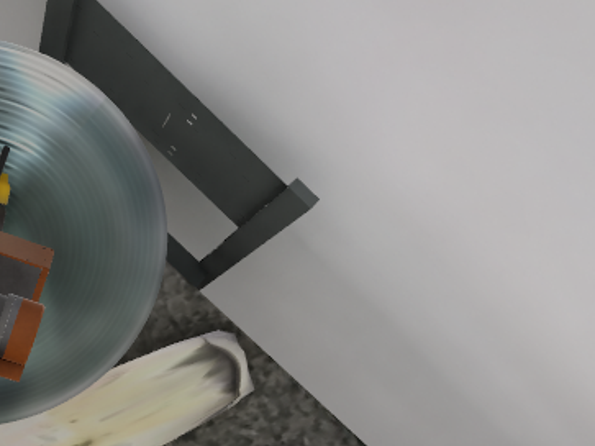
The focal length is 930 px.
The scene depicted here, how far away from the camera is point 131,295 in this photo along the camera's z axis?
946 mm

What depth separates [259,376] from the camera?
114.5cm

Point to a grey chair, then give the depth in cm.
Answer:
(123, 68), 113.9 cm

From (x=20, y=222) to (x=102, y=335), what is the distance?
17.0cm

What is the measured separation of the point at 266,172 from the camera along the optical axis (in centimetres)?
109.3

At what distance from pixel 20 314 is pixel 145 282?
0.314 m

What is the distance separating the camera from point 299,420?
1.148 meters

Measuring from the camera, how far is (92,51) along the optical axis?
1164mm

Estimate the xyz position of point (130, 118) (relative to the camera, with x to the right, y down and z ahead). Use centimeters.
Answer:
(-22.3, -13.8, 124.1)

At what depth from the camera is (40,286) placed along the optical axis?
776 millimetres

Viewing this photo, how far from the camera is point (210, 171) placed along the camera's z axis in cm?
119.3

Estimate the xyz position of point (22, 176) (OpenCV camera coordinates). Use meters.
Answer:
(-0.298, -0.051, 0.996)

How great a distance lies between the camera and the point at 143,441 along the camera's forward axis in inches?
40.30
